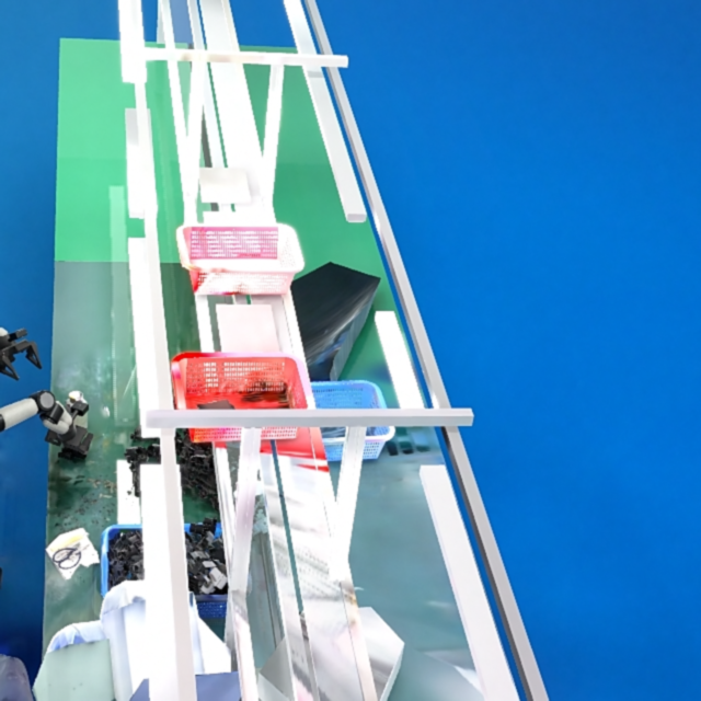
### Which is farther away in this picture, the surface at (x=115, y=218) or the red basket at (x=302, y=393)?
The surface at (x=115, y=218) is further away.

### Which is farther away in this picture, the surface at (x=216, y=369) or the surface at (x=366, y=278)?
The surface at (x=366, y=278) is further away.

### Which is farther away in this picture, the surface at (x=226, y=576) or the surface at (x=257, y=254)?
The surface at (x=257, y=254) is further away.

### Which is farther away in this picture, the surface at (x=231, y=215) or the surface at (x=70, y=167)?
The surface at (x=70, y=167) is further away.

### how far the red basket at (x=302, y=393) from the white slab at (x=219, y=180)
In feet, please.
Approximately 4.7 feet.

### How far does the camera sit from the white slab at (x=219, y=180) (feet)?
Depth: 17.6 feet.

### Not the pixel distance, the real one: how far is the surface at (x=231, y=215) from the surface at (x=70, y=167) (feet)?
About 3.6 feet.

